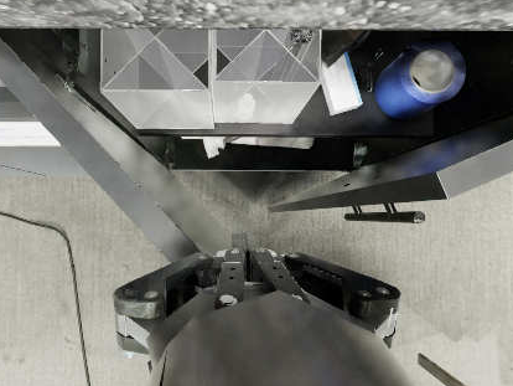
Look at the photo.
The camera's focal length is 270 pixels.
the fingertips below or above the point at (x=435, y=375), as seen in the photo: above
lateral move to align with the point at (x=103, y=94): 7.3 inches left
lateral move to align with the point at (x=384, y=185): 4.9 inches right
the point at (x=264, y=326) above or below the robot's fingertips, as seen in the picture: below
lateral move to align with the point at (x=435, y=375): 12.0 inches right
